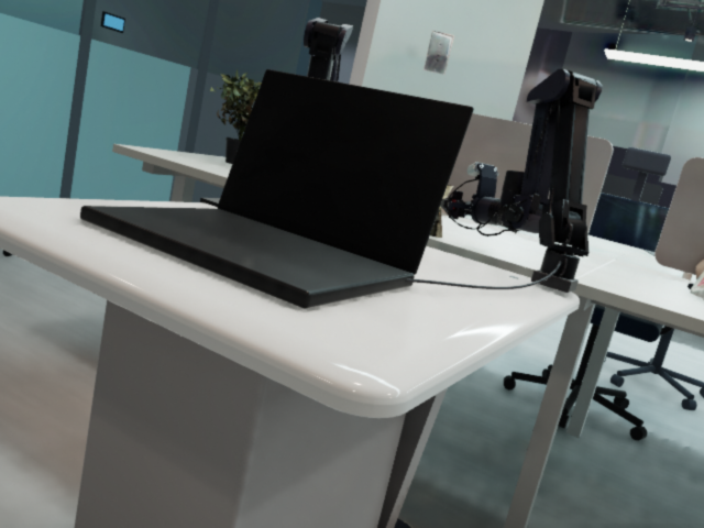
Depth of pixel (373, 246) from the viewer? I need it in m. Tell me briefly.
It's 0.90 m away.

The laptop at pixel (334, 197) is how far from the camera? I need it in m. Tell me briefly.
Estimated at 0.94 m.

Which object has the greater depth, pixel (73, 396) or pixel (538, 318)? Tell me briefly.
That's pixel (73, 396).

